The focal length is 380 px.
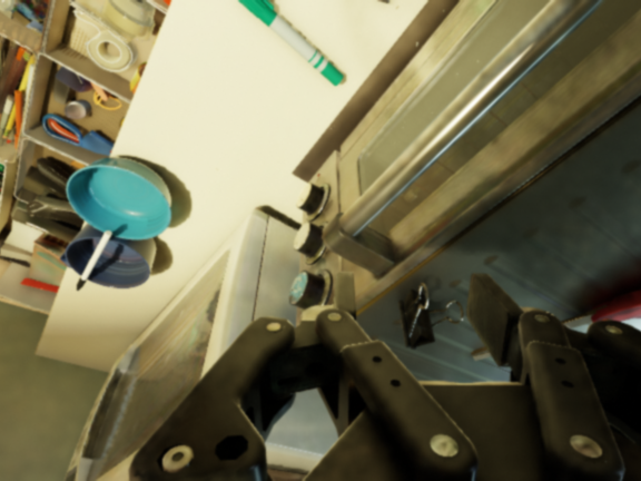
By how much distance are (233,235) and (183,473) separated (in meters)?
0.47

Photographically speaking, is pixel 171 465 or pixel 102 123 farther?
pixel 102 123

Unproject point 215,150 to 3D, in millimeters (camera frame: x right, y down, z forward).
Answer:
(-127, -109, 472)

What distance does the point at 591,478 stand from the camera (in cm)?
6.2

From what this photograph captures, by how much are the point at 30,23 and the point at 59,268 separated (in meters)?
0.47

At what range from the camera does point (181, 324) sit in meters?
0.50

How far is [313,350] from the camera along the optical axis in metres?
0.11

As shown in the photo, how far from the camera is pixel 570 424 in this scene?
71 mm

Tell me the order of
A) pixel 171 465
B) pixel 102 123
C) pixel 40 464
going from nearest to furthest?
pixel 171 465, pixel 102 123, pixel 40 464

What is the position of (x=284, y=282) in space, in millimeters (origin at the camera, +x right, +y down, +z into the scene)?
(-42, 50, 462)

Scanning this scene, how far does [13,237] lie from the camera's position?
81.9cm

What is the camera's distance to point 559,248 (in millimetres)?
224

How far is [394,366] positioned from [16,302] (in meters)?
0.95

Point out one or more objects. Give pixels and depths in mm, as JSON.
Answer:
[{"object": "black binder clip", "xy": [417, 314], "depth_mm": 236}, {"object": "tape dispenser", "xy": [106, 9], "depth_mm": 494}]

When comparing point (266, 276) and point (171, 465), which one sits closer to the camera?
point (171, 465)

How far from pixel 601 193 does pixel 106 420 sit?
0.71 meters

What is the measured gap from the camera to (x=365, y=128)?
396mm

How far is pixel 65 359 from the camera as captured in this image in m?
0.84
